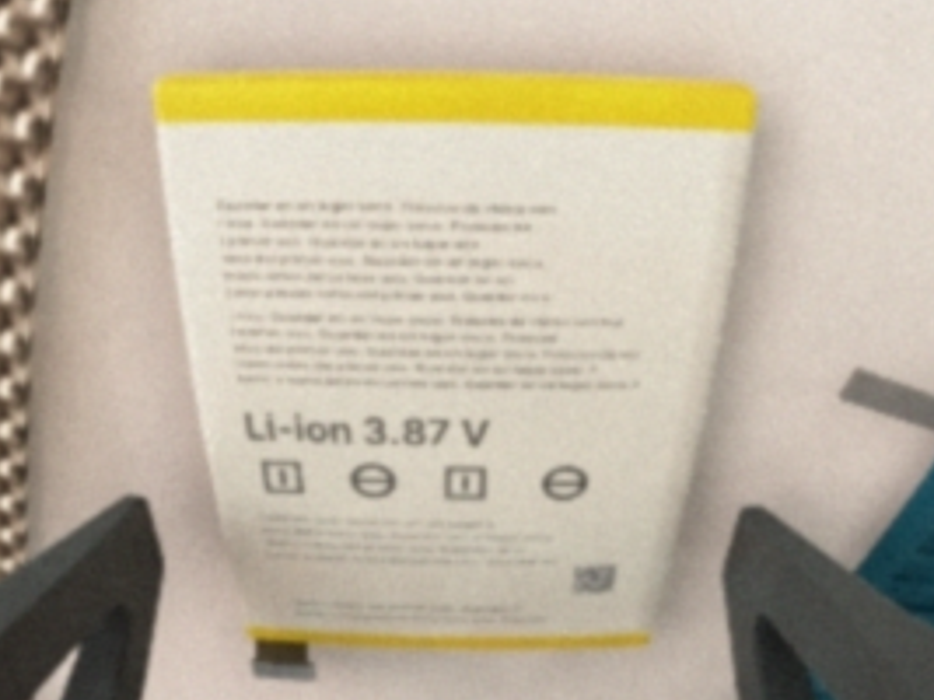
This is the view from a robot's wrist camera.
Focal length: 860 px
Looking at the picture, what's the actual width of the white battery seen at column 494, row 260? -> Just about 6.4 cm.
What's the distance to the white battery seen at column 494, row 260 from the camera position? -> Close to 9.5 cm.
